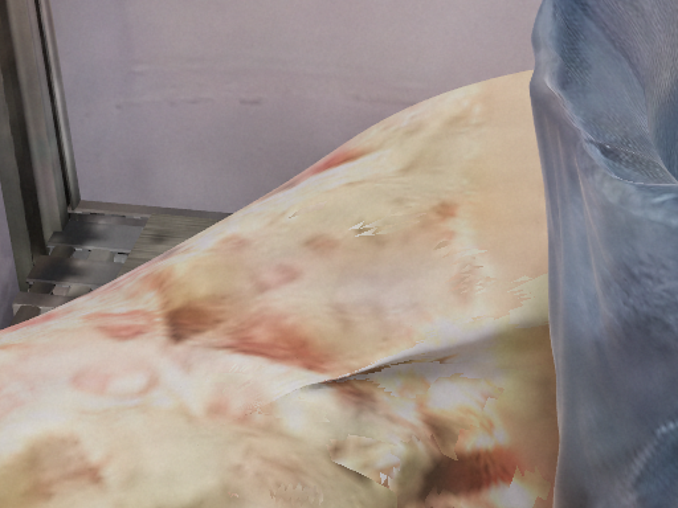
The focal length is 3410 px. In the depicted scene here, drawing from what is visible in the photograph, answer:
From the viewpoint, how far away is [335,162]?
4.937 feet

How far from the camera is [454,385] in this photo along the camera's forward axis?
1.400 metres

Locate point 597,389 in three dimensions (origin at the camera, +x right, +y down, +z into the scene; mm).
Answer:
(91, 48, 1197)

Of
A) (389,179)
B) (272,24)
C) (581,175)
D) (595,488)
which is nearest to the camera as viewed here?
(581,175)

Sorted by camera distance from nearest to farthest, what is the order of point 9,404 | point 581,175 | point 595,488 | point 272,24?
1. point 581,175
2. point 595,488
3. point 9,404
4. point 272,24

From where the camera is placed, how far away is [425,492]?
1.354 m

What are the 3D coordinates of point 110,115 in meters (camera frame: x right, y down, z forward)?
(-0.110, -0.067, 1.648)

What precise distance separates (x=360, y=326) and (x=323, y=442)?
0.210 ft

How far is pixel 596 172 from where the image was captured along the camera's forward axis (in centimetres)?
112.1

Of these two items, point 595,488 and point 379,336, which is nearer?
point 595,488

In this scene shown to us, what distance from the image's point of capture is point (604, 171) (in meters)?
1.120

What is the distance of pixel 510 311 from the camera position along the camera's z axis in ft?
4.557

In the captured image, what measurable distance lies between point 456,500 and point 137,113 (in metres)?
0.356

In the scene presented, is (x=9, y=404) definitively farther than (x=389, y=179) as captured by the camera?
No

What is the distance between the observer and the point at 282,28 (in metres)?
1.590

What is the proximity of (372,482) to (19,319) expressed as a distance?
319 millimetres

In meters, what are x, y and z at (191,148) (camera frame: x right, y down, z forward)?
(-0.071, -0.051, 1.646)

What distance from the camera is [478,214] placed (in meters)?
1.420

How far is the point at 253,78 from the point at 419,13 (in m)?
0.094

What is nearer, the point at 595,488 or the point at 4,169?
the point at 595,488

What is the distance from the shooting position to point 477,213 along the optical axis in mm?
1421

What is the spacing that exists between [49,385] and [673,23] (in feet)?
1.009

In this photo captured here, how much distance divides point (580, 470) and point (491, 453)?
0.533 feet
